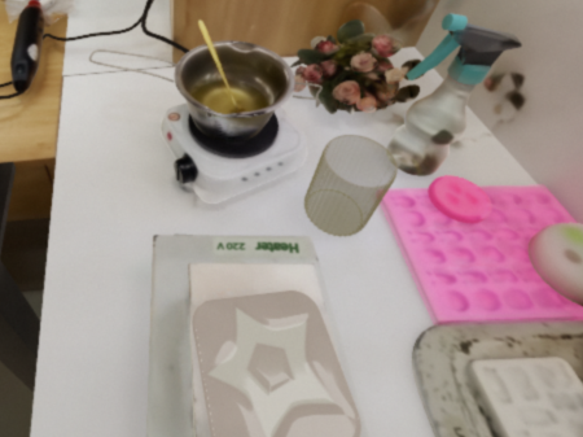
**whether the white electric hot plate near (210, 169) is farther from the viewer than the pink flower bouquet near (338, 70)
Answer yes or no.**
No.

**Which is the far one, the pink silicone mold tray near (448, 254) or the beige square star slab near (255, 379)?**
The pink silicone mold tray.

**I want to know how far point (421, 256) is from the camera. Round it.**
48 cm.

